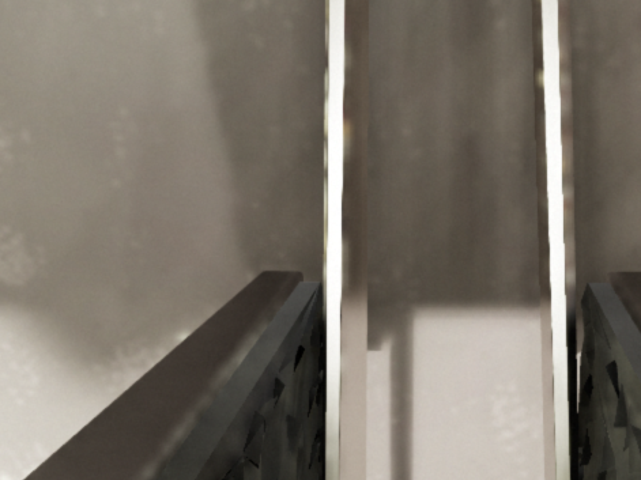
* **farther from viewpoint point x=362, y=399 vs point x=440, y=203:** point x=440, y=203
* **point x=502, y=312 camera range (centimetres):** 11.8
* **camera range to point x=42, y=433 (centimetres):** 13.5
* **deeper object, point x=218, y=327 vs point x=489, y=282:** point x=489, y=282
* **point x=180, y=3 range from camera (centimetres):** 10.8
